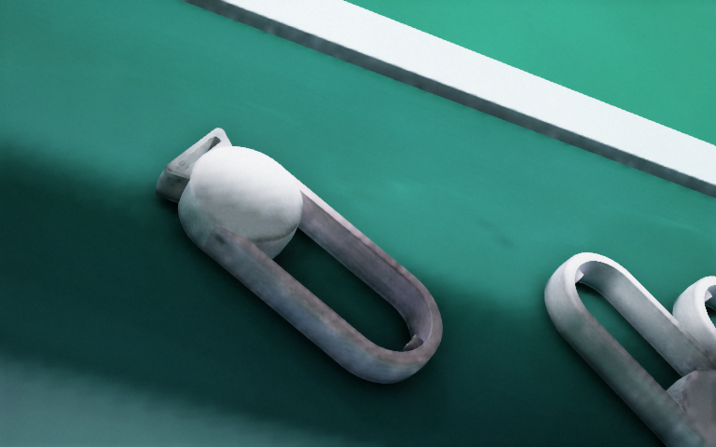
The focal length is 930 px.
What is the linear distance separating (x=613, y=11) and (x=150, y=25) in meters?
0.363

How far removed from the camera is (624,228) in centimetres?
54.9

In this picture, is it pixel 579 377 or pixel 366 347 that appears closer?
pixel 366 347

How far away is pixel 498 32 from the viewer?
602 millimetres

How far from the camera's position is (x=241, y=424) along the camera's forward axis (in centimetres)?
36.9

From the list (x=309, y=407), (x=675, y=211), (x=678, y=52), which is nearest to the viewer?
(x=309, y=407)

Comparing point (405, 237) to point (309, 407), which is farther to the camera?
point (405, 237)

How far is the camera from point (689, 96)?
65.7 cm

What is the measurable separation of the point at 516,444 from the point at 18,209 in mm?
240

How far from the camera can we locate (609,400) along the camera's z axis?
461mm

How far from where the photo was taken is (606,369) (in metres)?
0.462

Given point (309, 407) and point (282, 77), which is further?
point (282, 77)

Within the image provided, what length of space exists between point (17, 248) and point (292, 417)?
130 millimetres

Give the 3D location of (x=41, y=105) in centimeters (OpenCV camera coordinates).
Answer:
(-14.3, -5.3, 42.1)

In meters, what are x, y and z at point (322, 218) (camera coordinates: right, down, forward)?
(-0.017, -0.002, 0.430)

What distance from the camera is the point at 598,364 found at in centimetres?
46.4

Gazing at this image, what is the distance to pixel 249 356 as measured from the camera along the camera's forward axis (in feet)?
1.278

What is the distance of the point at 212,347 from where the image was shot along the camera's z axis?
15.13 inches

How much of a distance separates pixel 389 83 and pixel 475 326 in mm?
161

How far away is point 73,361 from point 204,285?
68mm

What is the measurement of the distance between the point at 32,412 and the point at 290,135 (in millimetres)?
199

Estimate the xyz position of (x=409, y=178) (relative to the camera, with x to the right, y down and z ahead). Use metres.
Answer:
(0.028, -0.024, 0.497)

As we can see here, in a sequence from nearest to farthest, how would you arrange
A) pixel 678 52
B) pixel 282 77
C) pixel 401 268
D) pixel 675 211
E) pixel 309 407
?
pixel 309 407, pixel 401 268, pixel 282 77, pixel 675 211, pixel 678 52
